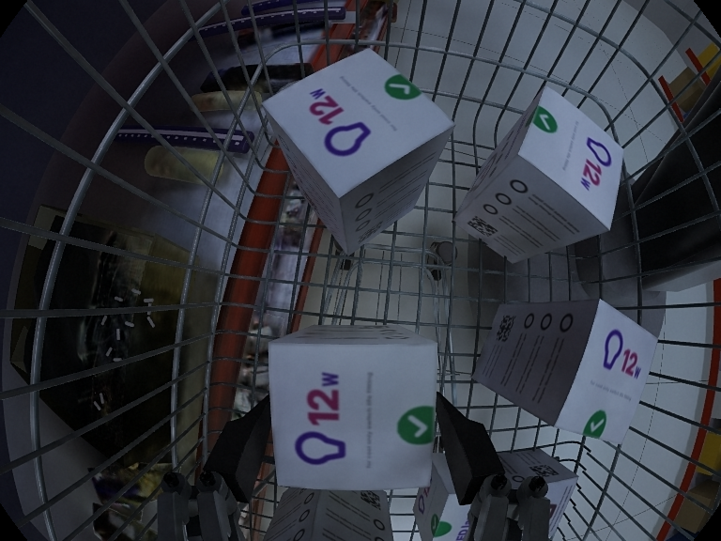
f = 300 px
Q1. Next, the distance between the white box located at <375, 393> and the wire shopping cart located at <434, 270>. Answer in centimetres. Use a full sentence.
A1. The white box located at <375, 393> and the wire shopping cart located at <434, 270> sit about 55.1 centimeters from each other.

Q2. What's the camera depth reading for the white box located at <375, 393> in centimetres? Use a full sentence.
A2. Along the camera's viewing axis, the white box located at <375, 393> is 10.6 centimeters out.

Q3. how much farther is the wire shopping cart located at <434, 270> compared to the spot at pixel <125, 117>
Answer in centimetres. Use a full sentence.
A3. The front-to-back separation from the spot at pixel <125, 117> back to the wire shopping cart located at <434, 270> is 55.2 centimeters.

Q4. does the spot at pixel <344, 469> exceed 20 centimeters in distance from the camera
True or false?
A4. False

